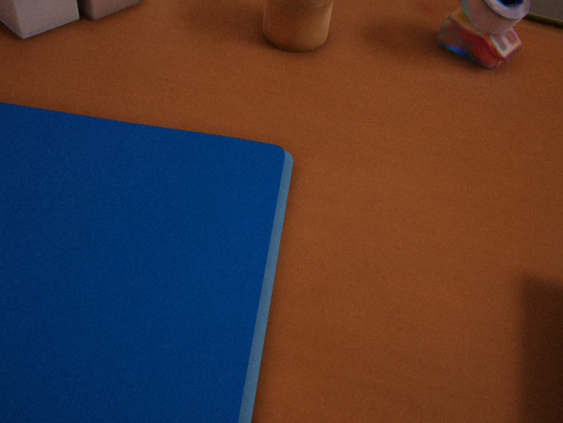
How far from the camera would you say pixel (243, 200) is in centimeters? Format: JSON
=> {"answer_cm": 34.1}
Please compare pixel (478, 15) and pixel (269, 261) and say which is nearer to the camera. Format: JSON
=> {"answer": "pixel (269, 261)"}
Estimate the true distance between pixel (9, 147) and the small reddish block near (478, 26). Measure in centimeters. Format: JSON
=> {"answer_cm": 32.8}
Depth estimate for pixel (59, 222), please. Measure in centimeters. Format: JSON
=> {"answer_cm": 32.3}
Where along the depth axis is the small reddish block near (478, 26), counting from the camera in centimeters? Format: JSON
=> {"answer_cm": 43.6}
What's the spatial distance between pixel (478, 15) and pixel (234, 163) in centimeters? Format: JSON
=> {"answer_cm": 21.5}
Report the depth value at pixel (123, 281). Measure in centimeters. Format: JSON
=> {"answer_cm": 30.1}
